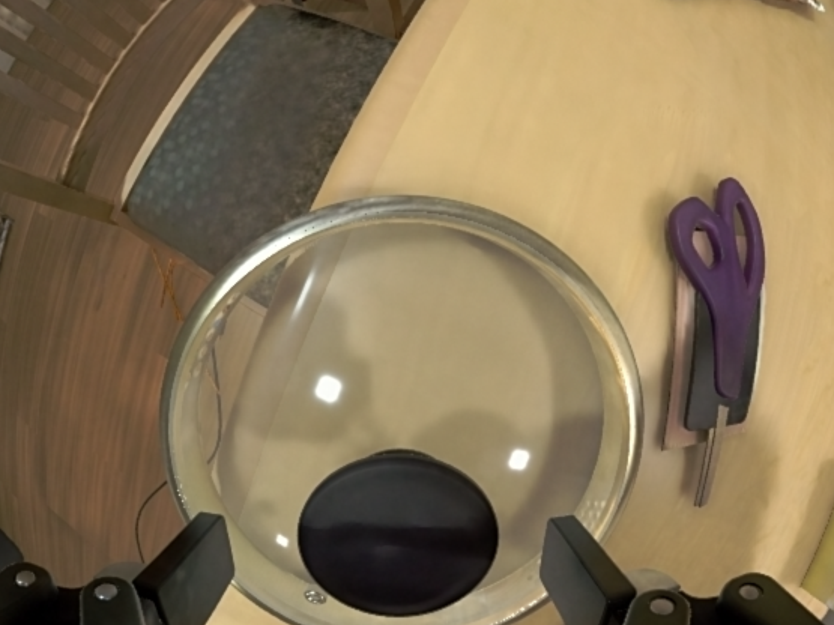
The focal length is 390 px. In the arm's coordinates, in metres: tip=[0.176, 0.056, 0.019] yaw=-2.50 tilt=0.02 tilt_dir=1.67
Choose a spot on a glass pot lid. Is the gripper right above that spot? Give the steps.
Glass pot lid: pixel (445, 352)
Going straight down, the gripper lands at: (389, 509)
Gap right in the image ≈ 0.017 m
Gap up in the image ≈ 0.051 m
Image right, in the arm's axes = (cos(yaw), sin(yaw)) = (cos(-2.50), sin(-2.50)) = (-0.801, -0.598)
Image up, in the arm's axes = (-sin(yaw), cos(yaw)) = (0.598, -0.801)
Move = gap right × image right + gap up × image up = 0.017 × (-0.801, -0.598) + 0.051 × (0.598, -0.801) = (0.017, -0.051) m
New position = tip + move = (0.176, 0.056) + (0.017, -0.051) = (0.193, 0.005) m
Distance to move = √(0.017² + (-0.051)²) = 0.054 m
Lined up (within 0.02 m)? 0.054 ≥ 0.02, so no
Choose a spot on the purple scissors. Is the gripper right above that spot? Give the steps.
Purple scissors: pixel (725, 301)
Going straight down, the gripper lands at: (389, 509)
Gap right in the image ≈ 0.167 m
Gap up in the image ≈ 0.070 m
Image right, in the arm's axes = (cos(yaw), sin(yaw)) = (cos(-2.50), sin(-2.50)) = (-0.801, -0.598)
Image up, in the arm's axes = (-sin(yaw), cos(yaw)) = (0.598, -0.801)
Move = gap right × image right + gap up × image up = 0.167 × (-0.801, -0.598) + 0.070 × (0.598, -0.801) = (-0.092, -0.156) m
New position = tip + move = (0.176, 0.056) + (-0.092, -0.156) = (0.084, -0.100) m
Distance to move = √((-0.092)² + (-0.156)²) = 0.181 m
Lined up (within 0.02 m)? 0.181 ≥ 0.02, so no
